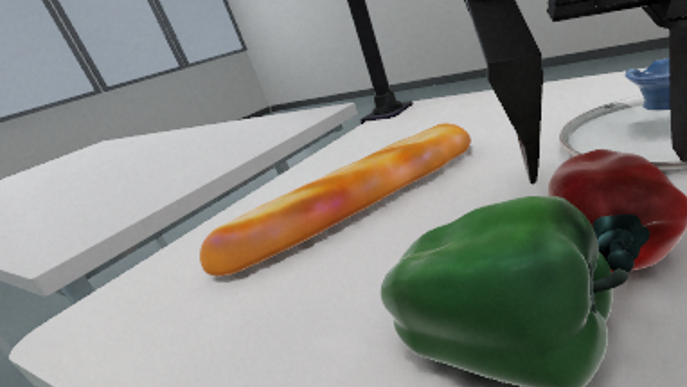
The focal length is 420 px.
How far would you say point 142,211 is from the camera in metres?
0.615

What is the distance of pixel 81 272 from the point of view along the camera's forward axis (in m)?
0.535

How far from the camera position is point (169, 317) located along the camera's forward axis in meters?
0.321

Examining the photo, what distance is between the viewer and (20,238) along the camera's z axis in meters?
0.690

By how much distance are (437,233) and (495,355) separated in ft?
0.204

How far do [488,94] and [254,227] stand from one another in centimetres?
43.7

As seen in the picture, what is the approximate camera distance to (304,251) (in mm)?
344

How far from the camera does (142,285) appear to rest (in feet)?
1.279

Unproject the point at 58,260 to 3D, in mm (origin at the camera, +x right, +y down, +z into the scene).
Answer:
(-315, 78, 535)

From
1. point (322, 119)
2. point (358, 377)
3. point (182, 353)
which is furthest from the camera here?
point (322, 119)

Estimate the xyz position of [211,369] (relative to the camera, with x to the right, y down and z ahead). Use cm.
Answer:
(-7.2, 10.1, 24.9)

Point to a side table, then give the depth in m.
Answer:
(87, 224), 0.646 m

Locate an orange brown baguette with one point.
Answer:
(324, 198)

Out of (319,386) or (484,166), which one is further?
(484,166)

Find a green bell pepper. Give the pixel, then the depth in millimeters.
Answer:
[470,292], 138 millimeters

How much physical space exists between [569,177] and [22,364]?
0.385m

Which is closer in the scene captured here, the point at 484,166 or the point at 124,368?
the point at 124,368

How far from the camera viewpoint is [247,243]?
333mm

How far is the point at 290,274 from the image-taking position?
317 millimetres
